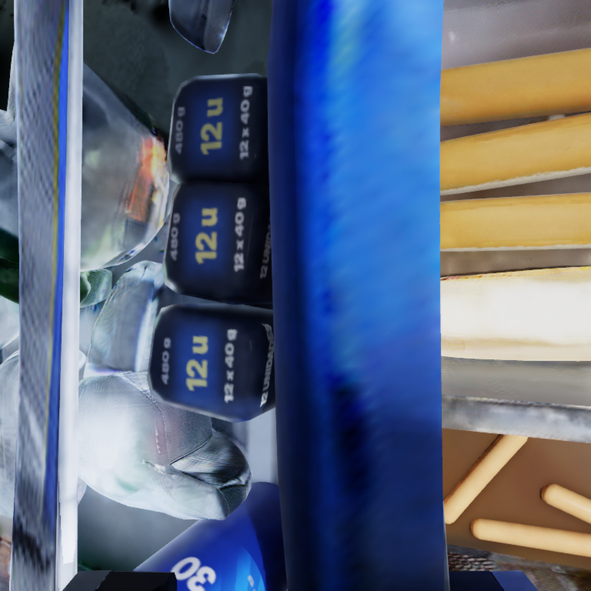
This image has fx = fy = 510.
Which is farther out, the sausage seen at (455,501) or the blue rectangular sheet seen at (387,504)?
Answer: sausage
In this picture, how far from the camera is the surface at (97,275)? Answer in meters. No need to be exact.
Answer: 0.59
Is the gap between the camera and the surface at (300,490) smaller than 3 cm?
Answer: no
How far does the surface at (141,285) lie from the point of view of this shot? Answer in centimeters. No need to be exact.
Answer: 50
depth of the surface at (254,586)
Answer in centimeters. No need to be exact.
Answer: 41
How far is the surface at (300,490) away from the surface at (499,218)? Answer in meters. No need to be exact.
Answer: 0.43
